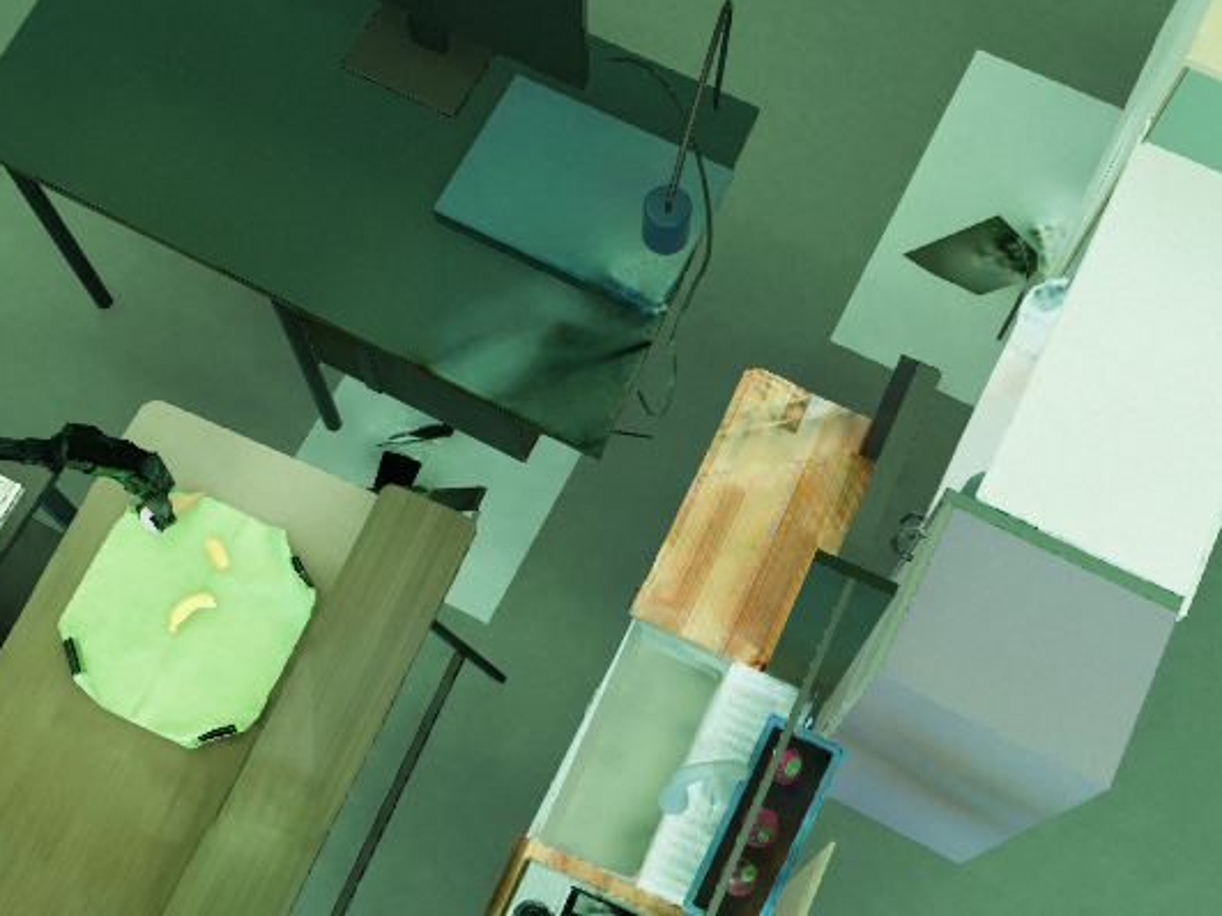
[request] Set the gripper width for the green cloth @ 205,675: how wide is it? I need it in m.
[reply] 0.29 m.
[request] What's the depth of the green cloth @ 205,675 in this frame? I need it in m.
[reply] 2.08 m.
